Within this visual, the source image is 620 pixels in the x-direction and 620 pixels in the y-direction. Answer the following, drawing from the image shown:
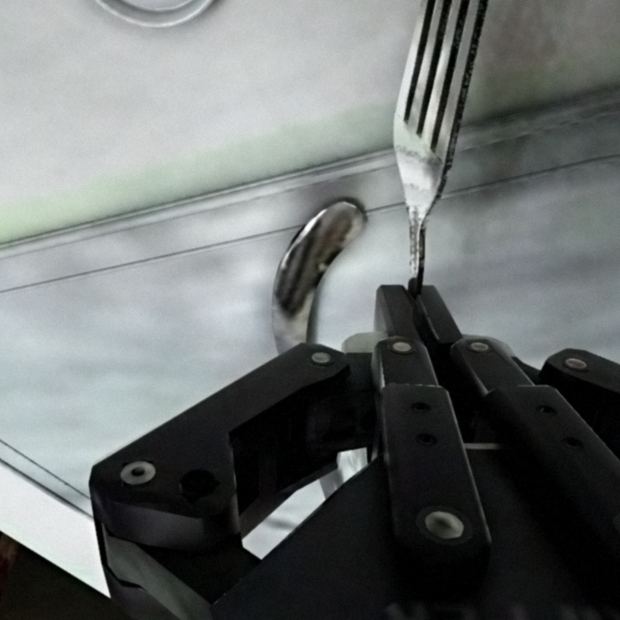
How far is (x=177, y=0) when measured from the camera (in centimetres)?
16.3

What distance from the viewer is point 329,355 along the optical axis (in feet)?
0.396

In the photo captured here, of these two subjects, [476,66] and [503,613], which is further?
[476,66]

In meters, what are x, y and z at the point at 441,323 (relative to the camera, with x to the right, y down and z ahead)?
(0.032, 0.004, 0.143)

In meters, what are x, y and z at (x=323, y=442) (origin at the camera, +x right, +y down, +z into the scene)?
(0.003, 0.028, 0.122)

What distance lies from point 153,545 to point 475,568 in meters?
0.045

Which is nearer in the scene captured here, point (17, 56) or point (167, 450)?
point (167, 450)

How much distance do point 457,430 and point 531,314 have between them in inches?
6.63

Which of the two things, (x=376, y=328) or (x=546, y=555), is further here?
(x=376, y=328)

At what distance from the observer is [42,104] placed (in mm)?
186

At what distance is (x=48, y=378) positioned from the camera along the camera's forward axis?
0.284m

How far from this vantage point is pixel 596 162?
0.637 feet

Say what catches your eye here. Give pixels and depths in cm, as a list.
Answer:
- spoon (295,311): 23.1 cm
- fork (436,137): 12.3 cm

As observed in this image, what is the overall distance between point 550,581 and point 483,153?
0.149 metres

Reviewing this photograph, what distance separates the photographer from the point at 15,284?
238 millimetres

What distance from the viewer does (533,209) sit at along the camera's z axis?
20.9 cm

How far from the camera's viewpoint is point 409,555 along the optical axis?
0.070 metres

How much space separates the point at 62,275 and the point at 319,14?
141mm
